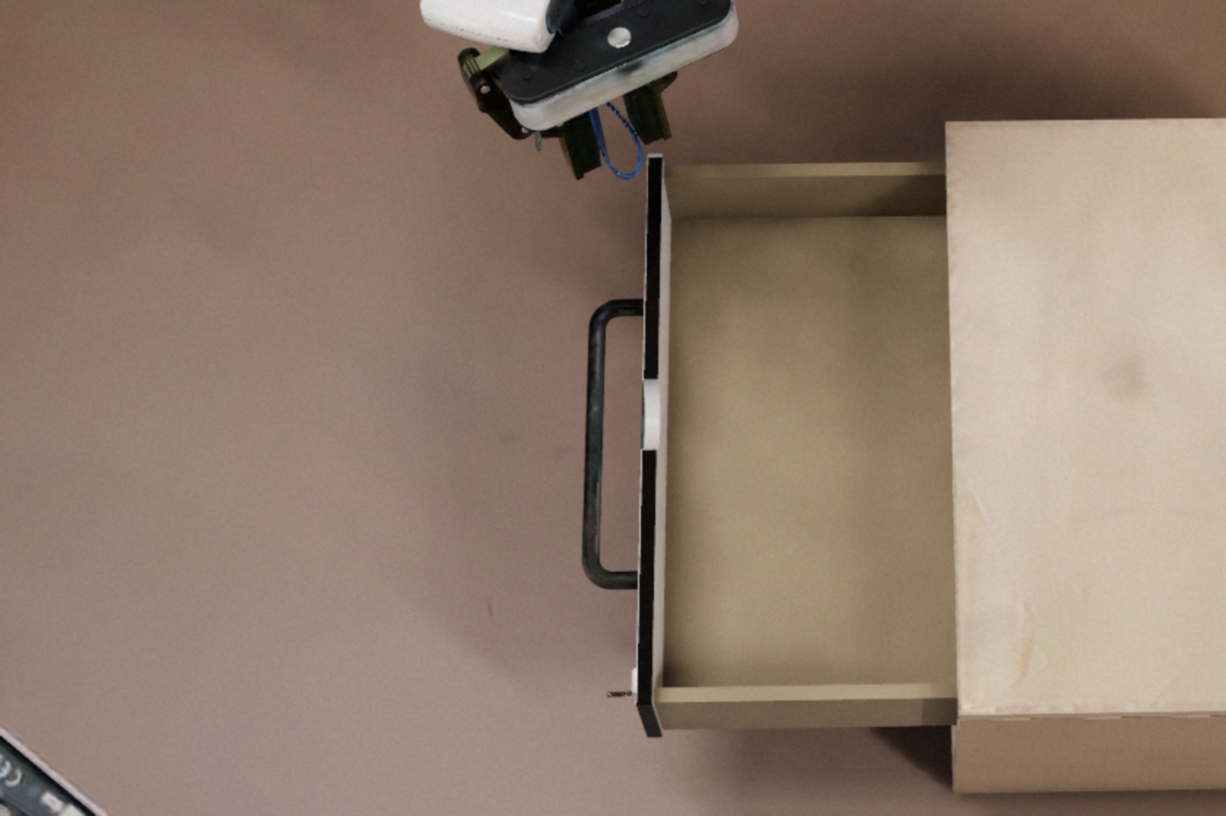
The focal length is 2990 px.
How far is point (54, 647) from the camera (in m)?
1.80
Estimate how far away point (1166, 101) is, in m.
1.96
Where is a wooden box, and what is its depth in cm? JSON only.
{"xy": [966, 363], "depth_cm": 166.1}
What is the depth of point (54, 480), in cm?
184.2
